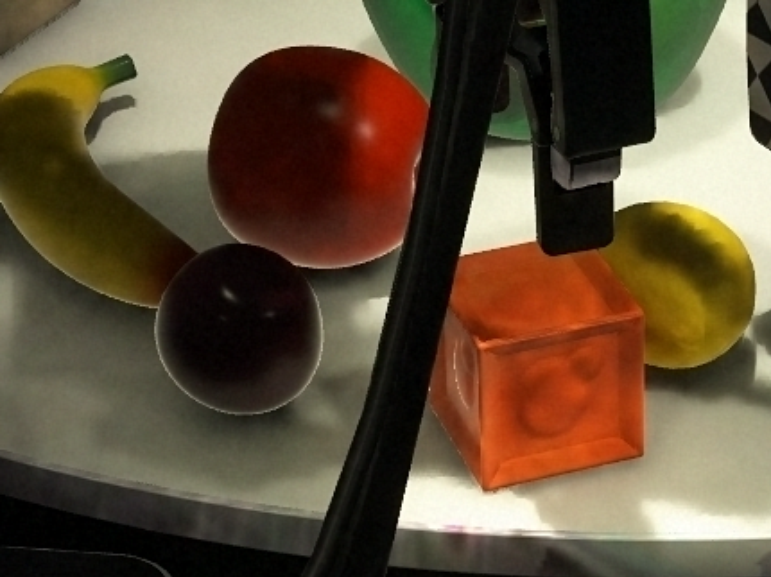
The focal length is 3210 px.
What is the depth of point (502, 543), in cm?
97.3
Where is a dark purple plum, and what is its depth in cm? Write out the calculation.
Location: (221, 339)
Edges: (238, 243), (238, 413)
Span in the image = 413 − 243 = 170 px
True span ≈ 5.4 cm
Depth = focal length × true span / span in the image = 3210 × 5.4 / 170 = 102.0 cm
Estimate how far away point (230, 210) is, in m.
1.078
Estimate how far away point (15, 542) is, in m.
2.265
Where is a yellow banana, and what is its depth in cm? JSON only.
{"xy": [60, 226], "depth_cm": 108.3}
